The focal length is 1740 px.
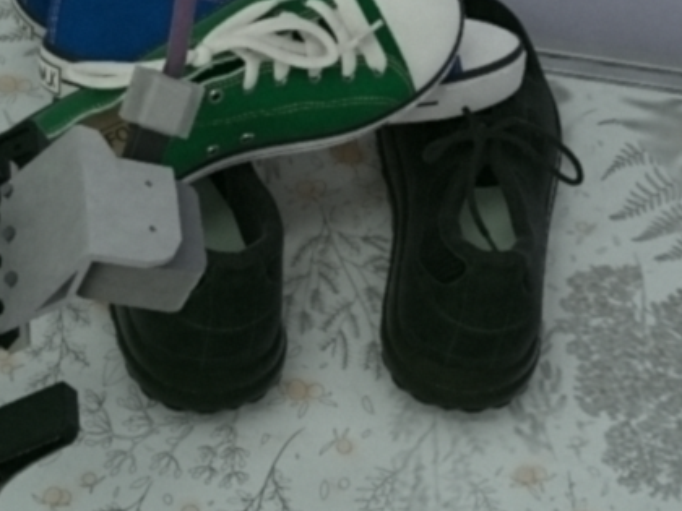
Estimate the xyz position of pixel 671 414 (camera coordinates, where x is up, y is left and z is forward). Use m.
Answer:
(-0.087, -0.181, 0.944)

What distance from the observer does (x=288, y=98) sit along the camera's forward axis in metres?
0.850

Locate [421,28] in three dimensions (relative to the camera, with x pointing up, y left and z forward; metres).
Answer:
(0.114, -0.041, 0.887)

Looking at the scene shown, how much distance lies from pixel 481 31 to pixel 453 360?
191 millimetres

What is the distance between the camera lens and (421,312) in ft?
2.923

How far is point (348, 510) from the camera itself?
0.890m

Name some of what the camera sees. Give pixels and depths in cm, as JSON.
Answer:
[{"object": "black shoe", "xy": [450, 203], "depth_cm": 91.3}]

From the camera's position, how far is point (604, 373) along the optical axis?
956 millimetres

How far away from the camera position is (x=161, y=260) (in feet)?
1.893

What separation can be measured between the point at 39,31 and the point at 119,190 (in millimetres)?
400

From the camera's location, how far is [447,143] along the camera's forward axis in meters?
0.927

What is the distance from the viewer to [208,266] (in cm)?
84.1

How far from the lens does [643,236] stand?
1.018 metres

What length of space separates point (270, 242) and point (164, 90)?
258 millimetres
